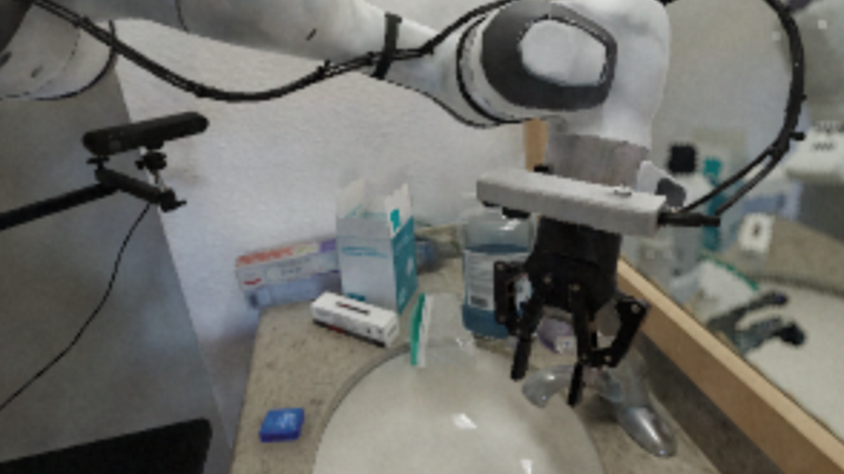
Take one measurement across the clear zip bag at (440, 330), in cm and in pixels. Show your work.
True size ≈ 10.1 cm
Opposite edges: (410, 330), (470, 330)
Size in the image = 470 - 410 = 60 px
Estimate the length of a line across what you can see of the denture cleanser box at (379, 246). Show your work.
True size ≈ 14.1 cm
Opposite edges: (337, 249), (416, 244)
Size in the image = √((416 - 337)² + (249 - 244)²) = 79 px
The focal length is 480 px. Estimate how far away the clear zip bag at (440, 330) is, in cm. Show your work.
Distance = focal length × true size / size in the image = 480 × 10.1 / 60 = 80.8 cm
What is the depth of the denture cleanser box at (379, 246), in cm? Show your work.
Distance = focal length × true size / size in the image = 480 × 14.1 / 79 = 85.7 cm
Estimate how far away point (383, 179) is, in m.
0.953
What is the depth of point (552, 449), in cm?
71.2
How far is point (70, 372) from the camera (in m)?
1.105
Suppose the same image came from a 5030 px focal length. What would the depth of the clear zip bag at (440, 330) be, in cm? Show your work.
Distance = focal length × true size / size in the image = 5030 × 10.1 / 60 = 846.7 cm
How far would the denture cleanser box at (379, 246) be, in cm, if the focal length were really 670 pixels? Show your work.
Distance = focal length × true size / size in the image = 670 × 14.1 / 79 = 119.6 cm
